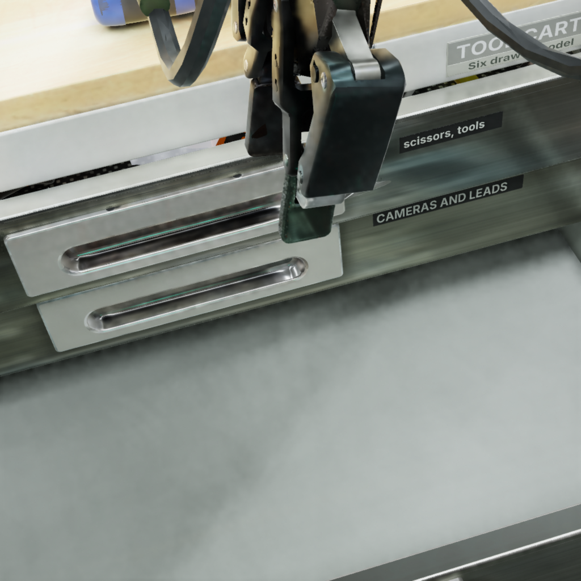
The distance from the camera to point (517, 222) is 28.4 in.
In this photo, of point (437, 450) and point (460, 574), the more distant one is point (437, 450).
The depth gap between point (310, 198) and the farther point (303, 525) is 11.7 in.
